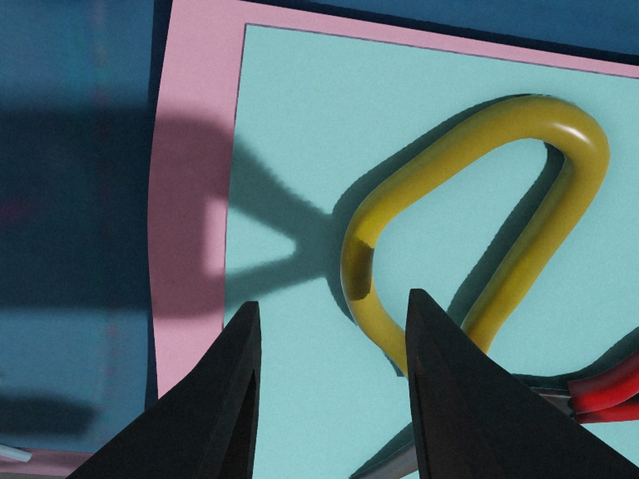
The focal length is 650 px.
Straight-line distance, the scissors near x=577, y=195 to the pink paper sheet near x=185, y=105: 8 cm.
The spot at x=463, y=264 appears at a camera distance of 16 cm.
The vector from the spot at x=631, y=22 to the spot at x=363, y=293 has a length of 8 cm.
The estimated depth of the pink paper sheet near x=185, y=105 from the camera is 13 cm.
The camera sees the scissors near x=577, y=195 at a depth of 13 cm.
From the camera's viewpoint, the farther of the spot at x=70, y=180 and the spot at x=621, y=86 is the spot at x=70, y=180.
